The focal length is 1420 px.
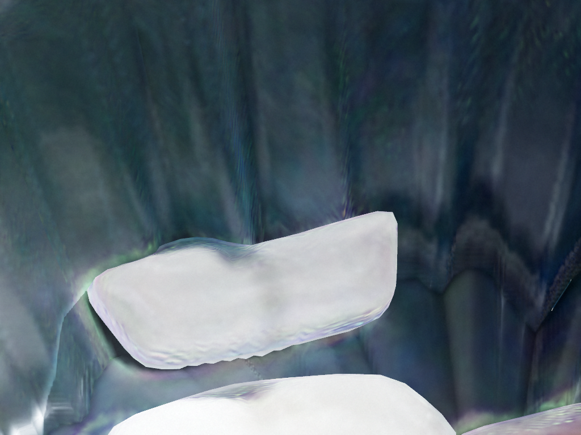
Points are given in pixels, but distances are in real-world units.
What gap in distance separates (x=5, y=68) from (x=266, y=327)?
8.7 cm

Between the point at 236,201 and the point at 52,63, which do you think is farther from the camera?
the point at 236,201

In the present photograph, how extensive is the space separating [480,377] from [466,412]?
0.012 metres

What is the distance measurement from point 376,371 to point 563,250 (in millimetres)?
63

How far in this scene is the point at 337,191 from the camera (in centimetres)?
38.3

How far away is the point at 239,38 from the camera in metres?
0.370

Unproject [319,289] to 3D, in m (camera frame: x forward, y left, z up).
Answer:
(0.337, -0.007, -0.017)

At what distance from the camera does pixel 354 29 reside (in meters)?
0.371

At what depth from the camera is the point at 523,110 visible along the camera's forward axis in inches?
15.11

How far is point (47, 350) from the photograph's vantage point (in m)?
0.349

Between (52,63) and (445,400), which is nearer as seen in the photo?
(52,63)

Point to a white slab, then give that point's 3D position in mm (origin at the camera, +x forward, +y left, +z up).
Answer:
(297,274), at (338, -2, -14)

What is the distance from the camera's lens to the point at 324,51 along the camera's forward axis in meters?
0.368

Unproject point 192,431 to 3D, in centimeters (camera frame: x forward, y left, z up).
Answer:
(29.9, 2.1, -4.5)

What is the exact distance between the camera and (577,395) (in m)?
0.375

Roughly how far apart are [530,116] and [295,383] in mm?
112

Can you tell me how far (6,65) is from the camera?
1.089 feet
